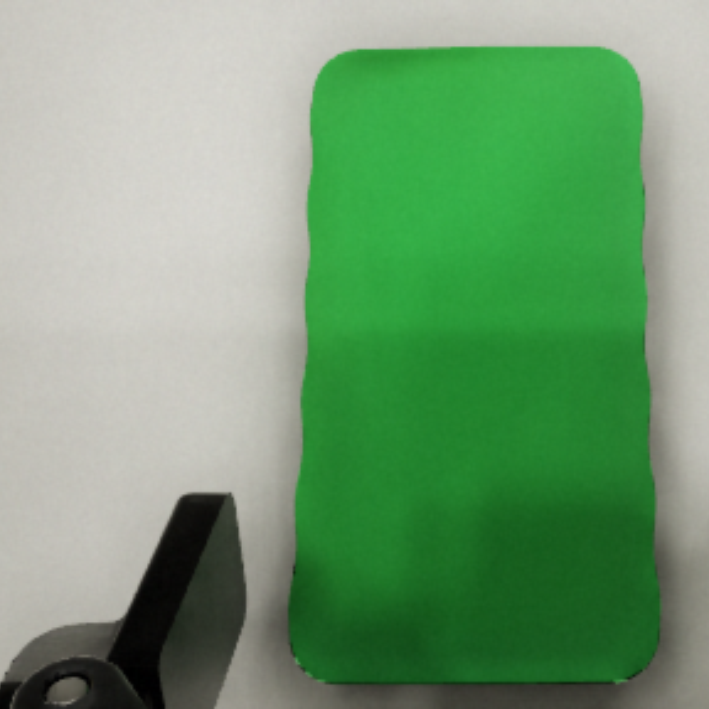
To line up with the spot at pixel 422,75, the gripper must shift left.
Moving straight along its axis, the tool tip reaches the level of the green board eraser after 18 mm.
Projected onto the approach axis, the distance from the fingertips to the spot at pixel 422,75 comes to 44 mm.
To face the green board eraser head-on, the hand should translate 10 mm left and 24 mm up.
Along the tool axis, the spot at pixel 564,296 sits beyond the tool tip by 19 mm.
